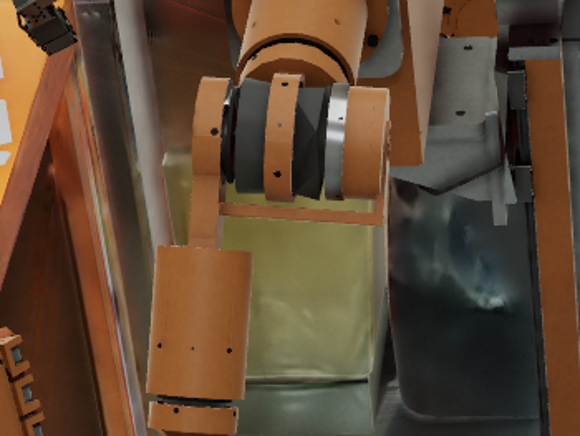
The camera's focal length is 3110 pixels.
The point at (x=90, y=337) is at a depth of 392 cm.
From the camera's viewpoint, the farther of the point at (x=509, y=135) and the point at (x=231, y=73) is the point at (x=231, y=73).
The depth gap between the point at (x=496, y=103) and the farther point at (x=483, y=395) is 126 cm.
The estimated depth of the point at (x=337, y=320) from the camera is 416 cm.
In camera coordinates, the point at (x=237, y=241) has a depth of 411 cm.
